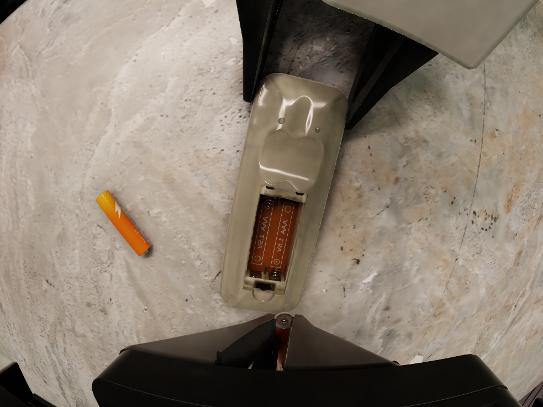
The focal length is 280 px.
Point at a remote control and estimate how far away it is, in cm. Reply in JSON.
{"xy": [292, 211], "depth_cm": 15.0}
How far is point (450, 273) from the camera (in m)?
0.193
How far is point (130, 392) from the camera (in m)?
0.030
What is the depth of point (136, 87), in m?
0.128
